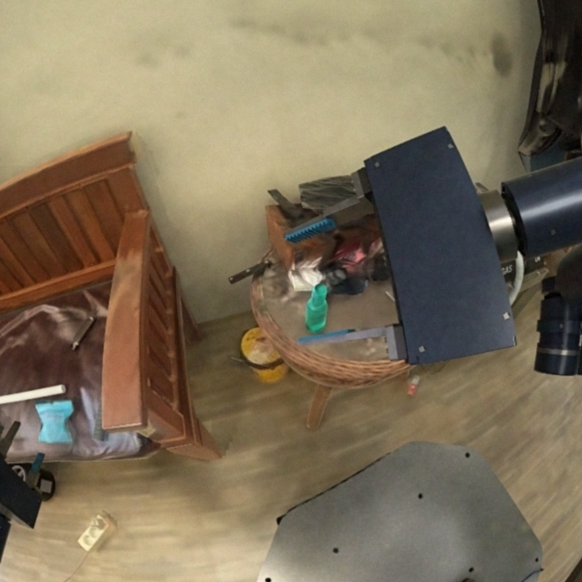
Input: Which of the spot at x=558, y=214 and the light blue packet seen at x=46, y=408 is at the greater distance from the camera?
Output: Looking at the spot at x=558, y=214 and the light blue packet seen at x=46, y=408, the one further back is the light blue packet seen at x=46, y=408.
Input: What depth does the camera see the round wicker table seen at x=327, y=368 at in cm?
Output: Looking through the camera, the round wicker table seen at x=327, y=368 is about 58.9 centimeters away.
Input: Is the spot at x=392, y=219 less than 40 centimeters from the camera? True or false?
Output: true
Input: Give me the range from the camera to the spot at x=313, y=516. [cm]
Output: In this image, the depth of the spot at x=313, y=516 is roughly 43.9 centimeters.
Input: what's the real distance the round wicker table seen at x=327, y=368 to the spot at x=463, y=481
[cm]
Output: Measured point to point, the round wicker table seen at x=327, y=368 and the spot at x=463, y=481 are 39.9 centimeters apart.
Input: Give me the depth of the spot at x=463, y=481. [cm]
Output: The camera sees the spot at x=463, y=481 at a depth of 45.2 centimeters.
